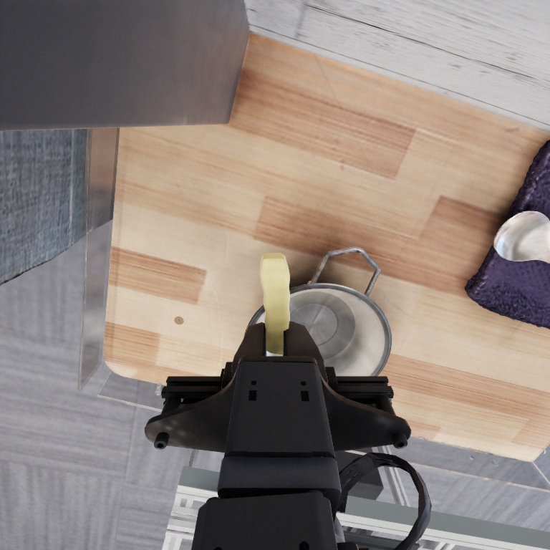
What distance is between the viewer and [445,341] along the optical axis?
0.250m

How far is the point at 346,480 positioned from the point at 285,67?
0.190 meters

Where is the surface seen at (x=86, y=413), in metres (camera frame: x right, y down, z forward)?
(-0.636, 0.467, 1.097)

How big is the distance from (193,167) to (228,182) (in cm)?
2.2

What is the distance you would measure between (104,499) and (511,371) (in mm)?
1570

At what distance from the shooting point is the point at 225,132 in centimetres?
18.9

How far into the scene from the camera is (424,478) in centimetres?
123.6

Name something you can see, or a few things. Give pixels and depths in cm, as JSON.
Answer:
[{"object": "yellow block", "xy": [276, 302], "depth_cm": 16.4}, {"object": "spoon", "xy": [523, 234], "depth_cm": 20.0}]

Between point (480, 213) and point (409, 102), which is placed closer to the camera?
point (409, 102)

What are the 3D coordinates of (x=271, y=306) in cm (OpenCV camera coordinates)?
(-0.2, 1.6, 16.5)

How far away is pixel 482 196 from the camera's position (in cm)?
20.4

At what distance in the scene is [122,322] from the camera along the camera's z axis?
0.242 m

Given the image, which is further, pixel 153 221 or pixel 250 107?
pixel 153 221

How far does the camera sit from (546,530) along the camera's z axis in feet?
4.519

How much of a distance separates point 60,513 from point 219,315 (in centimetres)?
166.4

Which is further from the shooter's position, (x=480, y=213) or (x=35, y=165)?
(x=480, y=213)

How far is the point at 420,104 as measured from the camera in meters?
0.183

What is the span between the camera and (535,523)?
1.356 meters
